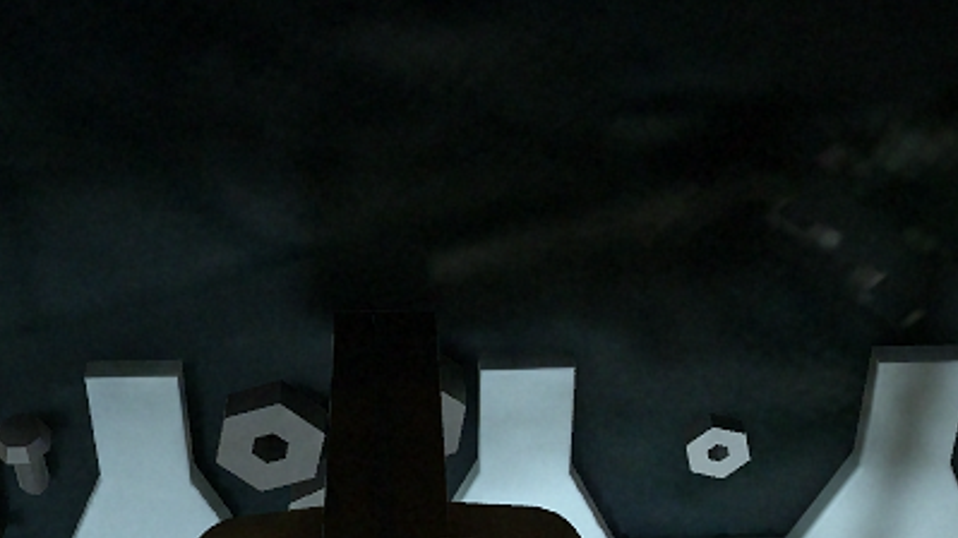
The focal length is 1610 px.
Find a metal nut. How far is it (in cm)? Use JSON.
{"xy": [274, 402], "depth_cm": 20.5}
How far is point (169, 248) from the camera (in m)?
0.197
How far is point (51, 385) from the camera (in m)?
0.209
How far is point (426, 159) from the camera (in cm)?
19.0
